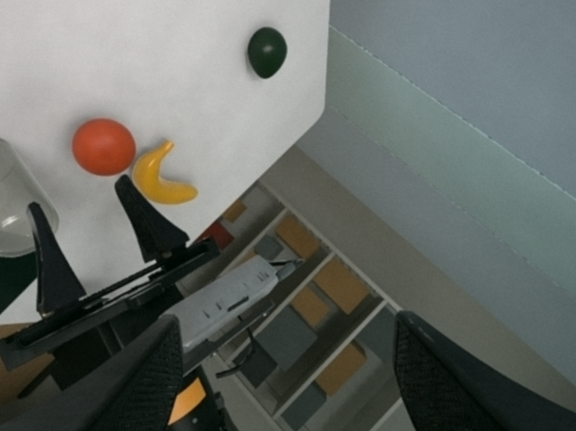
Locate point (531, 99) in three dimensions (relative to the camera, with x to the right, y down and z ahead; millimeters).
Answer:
(392, -188, 587)

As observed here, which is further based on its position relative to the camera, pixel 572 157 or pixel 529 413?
pixel 572 157

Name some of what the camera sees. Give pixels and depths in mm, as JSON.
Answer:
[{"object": "orange round fruit", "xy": [100, 144], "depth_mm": 348}, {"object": "yellow banana", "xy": [140, 176], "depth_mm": 465}, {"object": "dark green avocado", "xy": [271, 49], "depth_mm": 470}]

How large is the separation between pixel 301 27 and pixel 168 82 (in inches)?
9.89

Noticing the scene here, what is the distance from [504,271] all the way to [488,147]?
0.574m

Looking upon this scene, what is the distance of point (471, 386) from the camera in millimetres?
72

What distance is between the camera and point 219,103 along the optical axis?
1.729ft

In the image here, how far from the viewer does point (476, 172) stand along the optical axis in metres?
0.841

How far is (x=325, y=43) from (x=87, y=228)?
518 mm

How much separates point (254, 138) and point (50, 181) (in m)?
0.395

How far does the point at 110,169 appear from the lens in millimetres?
368

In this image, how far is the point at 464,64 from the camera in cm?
62.6

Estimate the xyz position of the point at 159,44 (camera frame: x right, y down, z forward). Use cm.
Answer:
(-14.1, -18.7, 36.9)

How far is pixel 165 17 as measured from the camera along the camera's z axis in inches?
13.81

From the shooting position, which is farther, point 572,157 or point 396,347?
point 572,157

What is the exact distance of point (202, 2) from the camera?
1.225 ft

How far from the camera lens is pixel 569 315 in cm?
105.8

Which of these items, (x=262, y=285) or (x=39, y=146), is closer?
(x=262, y=285)
